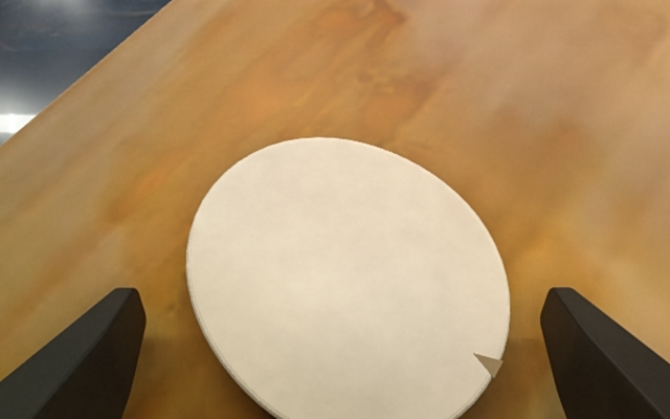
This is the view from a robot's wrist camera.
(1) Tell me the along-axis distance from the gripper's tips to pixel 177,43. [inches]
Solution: about 2.6 in
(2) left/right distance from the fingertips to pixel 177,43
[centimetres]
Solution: left 4.6 cm
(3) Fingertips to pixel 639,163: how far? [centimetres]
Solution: about 8.5 cm
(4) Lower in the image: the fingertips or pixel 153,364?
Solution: pixel 153,364
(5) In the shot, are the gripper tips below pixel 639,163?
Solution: yes
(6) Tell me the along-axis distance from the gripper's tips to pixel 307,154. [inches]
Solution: about 0.7 in
